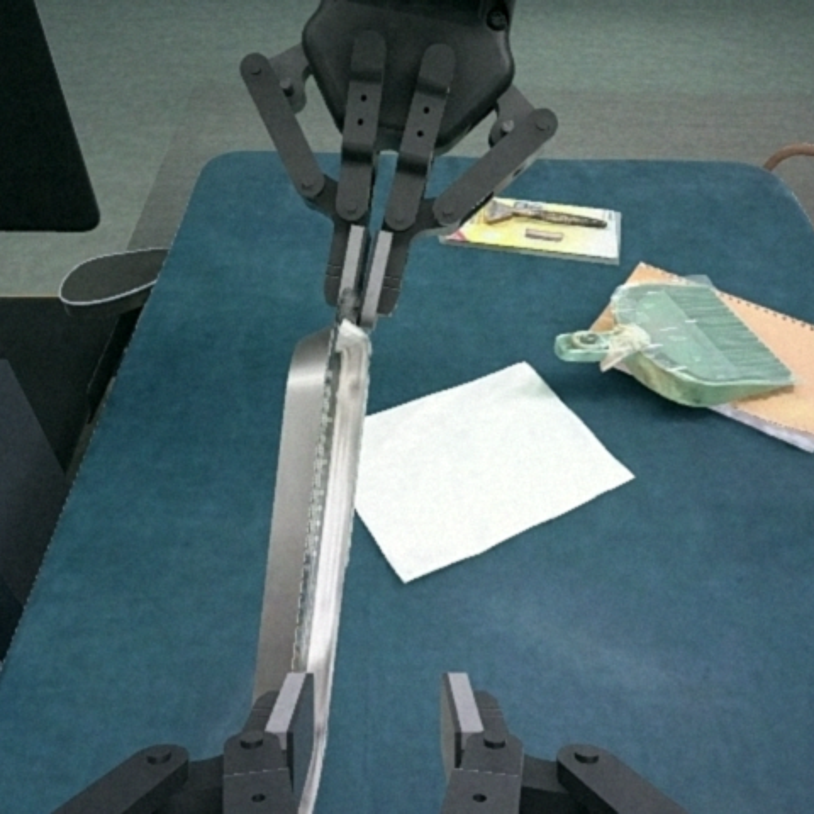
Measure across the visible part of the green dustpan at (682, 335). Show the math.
Physical size ≈ 17.5 cm
Edges: (610, 308), (811, 383)
Size in the image = √((811 − 610)² + (383 − 308)²) = 215 px
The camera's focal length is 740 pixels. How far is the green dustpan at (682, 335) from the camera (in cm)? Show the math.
Distance from the camera = focal length × physical size / size in the image = 740 × 17.5 / 215 = 60.2 cm
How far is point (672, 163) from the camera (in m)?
0.915
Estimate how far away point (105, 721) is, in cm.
44.3
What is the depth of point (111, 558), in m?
0.520
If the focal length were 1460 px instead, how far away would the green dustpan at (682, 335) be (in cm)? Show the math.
Distance from the camera = focal length × physical size / size in the image = 1460 × 17.5 / 215 = 118.8 cm
